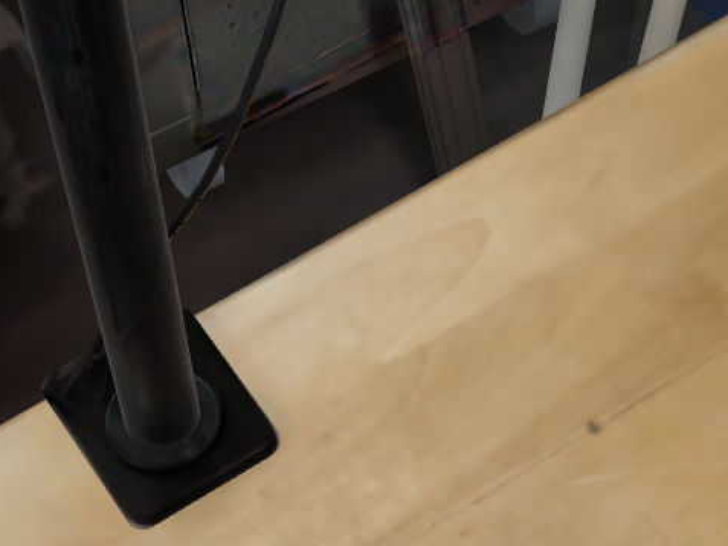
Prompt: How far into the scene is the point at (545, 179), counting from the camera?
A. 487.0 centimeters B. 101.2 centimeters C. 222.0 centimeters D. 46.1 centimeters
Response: B

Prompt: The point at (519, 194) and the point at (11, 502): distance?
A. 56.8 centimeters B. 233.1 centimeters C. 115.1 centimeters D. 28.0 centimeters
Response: D

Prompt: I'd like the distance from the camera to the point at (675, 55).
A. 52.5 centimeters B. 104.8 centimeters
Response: B

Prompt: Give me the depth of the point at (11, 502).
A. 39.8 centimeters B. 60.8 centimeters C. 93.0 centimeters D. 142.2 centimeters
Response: C

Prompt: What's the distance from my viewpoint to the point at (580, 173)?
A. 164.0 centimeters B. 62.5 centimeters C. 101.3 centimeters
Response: C

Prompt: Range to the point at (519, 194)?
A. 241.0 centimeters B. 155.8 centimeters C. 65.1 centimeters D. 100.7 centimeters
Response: D

